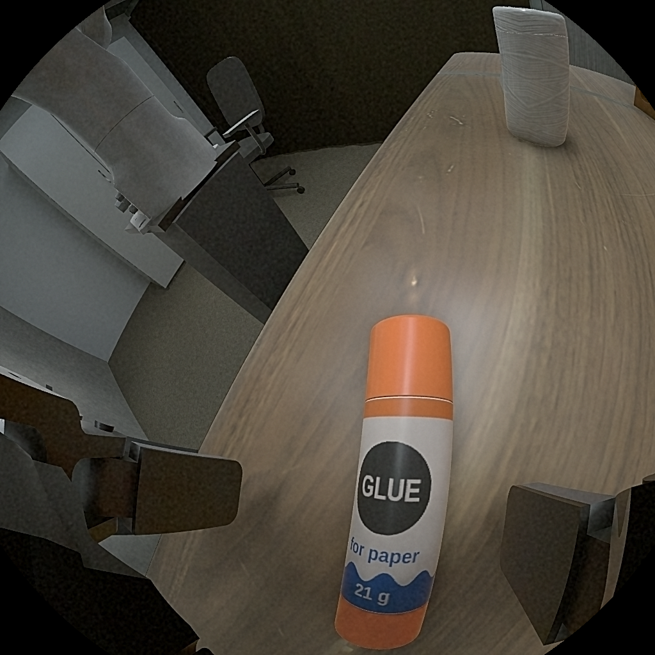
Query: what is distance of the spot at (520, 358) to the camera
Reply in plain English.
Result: Depth: 3 in.
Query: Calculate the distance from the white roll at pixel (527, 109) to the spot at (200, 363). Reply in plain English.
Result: It's about 63 in.
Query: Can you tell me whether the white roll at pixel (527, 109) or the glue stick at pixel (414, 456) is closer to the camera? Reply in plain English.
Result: It looks like the glue stick is nearer.
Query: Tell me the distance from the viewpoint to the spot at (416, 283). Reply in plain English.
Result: Depth: 4 in.
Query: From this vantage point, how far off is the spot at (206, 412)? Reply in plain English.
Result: Roughly 49 in.
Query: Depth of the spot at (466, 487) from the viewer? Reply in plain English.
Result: About 3 in.
